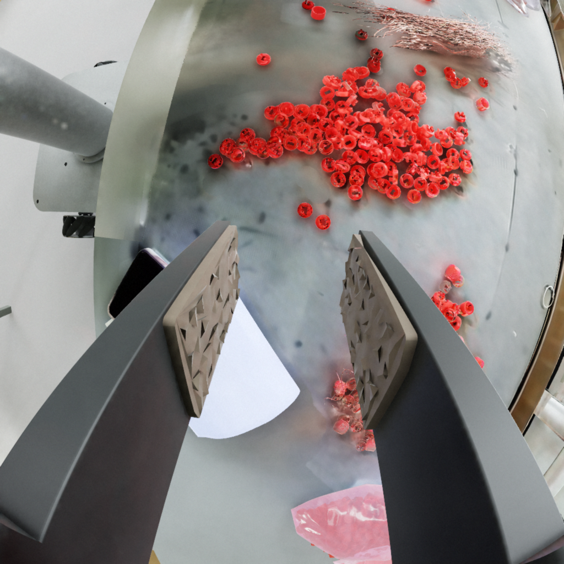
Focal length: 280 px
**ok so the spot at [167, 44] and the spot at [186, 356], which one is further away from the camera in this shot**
the spot at [167, 44]

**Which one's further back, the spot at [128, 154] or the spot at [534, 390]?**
the spot at [534, 390]

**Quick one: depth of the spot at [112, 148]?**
21.8 centimeters

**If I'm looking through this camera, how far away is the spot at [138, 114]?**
21.1 centimeters

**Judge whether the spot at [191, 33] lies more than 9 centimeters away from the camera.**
yes

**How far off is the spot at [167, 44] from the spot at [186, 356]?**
31.7 centimeters

